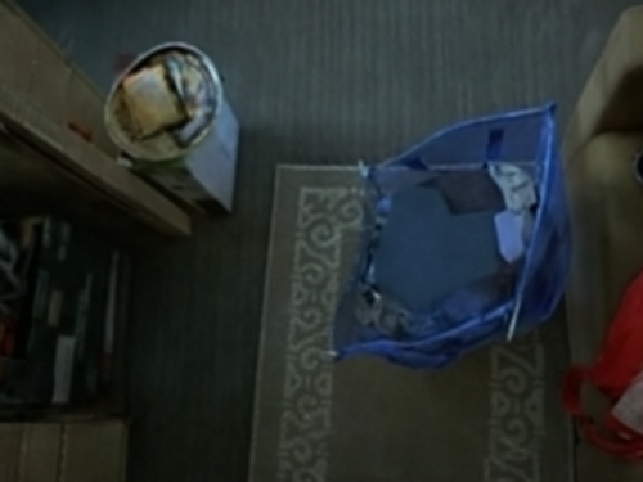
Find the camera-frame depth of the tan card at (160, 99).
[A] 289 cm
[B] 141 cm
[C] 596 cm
B

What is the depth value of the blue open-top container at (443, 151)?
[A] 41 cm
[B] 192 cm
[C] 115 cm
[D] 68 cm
C

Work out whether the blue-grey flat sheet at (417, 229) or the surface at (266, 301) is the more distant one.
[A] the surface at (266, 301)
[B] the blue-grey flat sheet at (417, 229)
A

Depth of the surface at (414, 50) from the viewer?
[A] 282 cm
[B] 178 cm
B

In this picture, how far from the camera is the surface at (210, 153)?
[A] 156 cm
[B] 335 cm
A

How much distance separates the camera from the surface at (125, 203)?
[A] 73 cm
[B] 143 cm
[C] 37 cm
B

